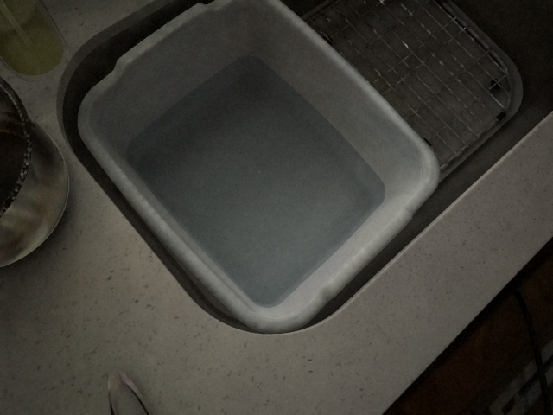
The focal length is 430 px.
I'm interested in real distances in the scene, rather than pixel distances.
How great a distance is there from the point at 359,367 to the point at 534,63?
64.9 cm

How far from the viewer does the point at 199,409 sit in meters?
0.40

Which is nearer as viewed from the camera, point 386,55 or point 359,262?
point 359,262

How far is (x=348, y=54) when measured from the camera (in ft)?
2.60

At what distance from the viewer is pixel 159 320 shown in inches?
16.25

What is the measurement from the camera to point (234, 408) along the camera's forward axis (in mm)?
400

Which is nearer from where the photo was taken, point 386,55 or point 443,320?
point 443,320

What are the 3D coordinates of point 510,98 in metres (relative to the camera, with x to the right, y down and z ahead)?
(0.422, -0.197, 0.774)

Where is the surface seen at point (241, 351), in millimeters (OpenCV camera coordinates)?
(-34, 139, 413)

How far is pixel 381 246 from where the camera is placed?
48.0 centimetres

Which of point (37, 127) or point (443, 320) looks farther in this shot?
point (443, 320)

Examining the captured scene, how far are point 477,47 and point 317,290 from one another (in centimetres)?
61.1

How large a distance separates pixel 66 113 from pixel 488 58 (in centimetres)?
73.4

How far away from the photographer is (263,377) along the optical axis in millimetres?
410

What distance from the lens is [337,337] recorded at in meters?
0.43

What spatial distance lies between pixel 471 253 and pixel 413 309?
9.2 cm

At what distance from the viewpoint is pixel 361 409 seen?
0.41 meters
